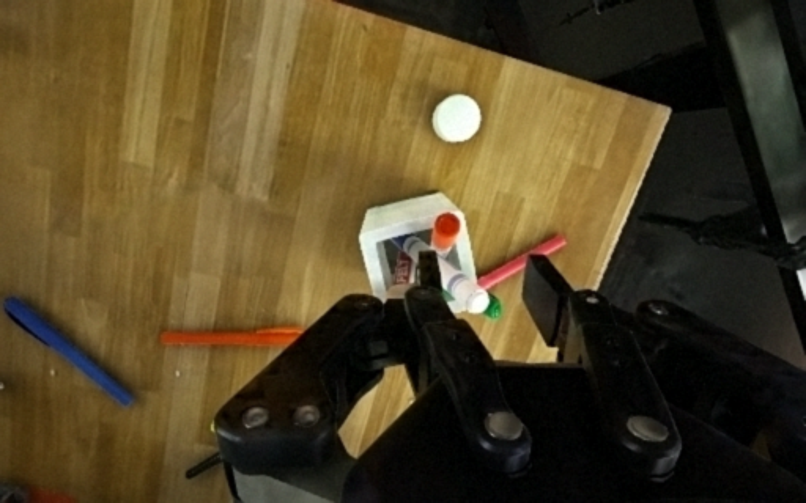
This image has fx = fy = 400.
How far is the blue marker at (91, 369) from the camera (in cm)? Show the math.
True span ≈ 7.5 cm
Edge pixels: (64, 347), (130, 402)
Span in the image = √((130 − 64)² + (402 − 347)²) = 86 px
Distance from the camera = focal length × true span / span in the image = 400 × 7.5 / 86 = 34.9 cm
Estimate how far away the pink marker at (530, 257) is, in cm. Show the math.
True span ≈ 7.5 cm
Edge pixels: (488, 281), (564, 239)
Span in the image = √((564 − 488)² + (281 − 239)²) = 87 px
Distance from the camera = focal length × true span / span in the image = 400 × 7.5 / 87 = 34.5 cm
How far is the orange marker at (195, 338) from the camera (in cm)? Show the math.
True span ≈ 7.5 cm
Edge pixels: (160, 338), (245, 338)
Span in the image = 245 − 160 = 85 px
Distance from the camera = focal length × true span / span in the image = 400 × 7.5 / 85 = 35.3 cm
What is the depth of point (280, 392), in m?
0.084
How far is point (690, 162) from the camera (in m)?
1.102
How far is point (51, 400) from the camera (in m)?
0.378
